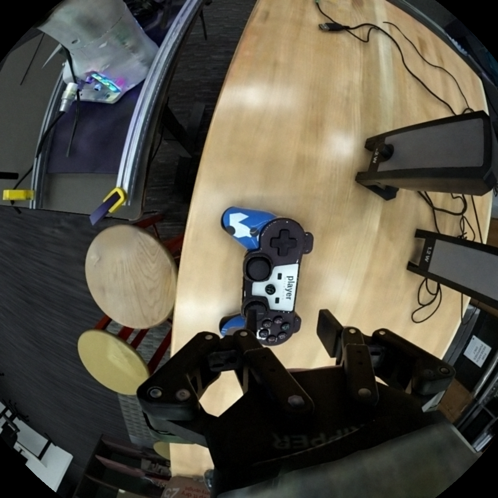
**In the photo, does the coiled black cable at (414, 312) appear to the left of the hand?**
Nope

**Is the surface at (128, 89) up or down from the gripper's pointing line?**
up

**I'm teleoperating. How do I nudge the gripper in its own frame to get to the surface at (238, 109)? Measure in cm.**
4.3 left, 20.7 up, 8.1 forward

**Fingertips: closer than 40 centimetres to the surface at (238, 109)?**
Yep

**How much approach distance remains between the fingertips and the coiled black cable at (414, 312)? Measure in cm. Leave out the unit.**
11.2

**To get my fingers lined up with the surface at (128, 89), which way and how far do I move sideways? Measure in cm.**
25.5 left

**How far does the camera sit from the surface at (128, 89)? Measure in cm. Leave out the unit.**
27.3

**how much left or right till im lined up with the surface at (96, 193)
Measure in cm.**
33.0 left

